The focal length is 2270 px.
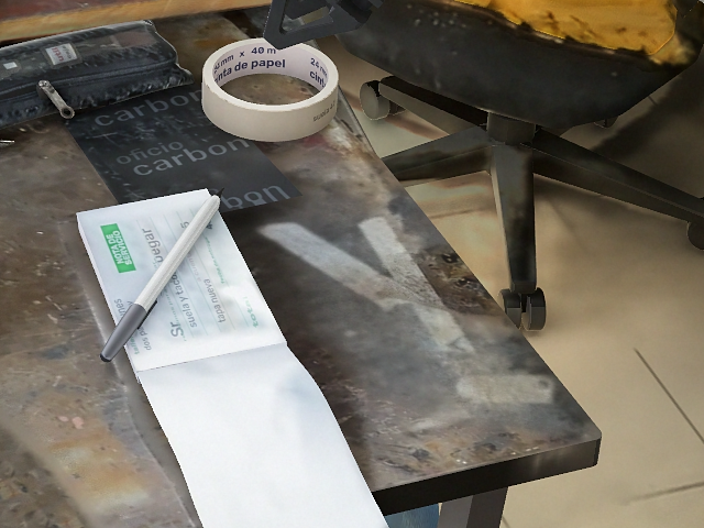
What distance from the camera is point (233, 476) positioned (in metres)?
1.30

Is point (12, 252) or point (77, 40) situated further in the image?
point (77, 40)

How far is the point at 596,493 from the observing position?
9.749 feet

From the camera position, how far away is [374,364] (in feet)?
4.58

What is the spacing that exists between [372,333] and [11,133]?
1.054 feet

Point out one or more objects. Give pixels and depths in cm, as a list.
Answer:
- black zipper pouch [95, 74]: 158.7 cm
- white pen [190, 237]: 145.1 cm

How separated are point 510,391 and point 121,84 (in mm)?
389

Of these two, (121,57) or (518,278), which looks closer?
(121,57)

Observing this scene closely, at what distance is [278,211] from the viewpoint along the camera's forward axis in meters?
1.52

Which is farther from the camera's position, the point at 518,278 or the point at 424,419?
the point at 518,278

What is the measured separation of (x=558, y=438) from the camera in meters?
1.35

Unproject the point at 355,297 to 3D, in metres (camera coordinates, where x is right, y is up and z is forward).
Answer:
(0.002, -0.021, 1.447)

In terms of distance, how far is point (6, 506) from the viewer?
1277mm

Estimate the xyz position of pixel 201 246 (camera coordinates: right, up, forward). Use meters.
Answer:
(-0.096, 0.011, 1.457)

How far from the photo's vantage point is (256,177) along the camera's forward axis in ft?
5.07

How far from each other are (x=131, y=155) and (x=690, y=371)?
175.6cm

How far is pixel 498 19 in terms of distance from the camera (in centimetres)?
313.9

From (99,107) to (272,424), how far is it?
36.9 centimetres
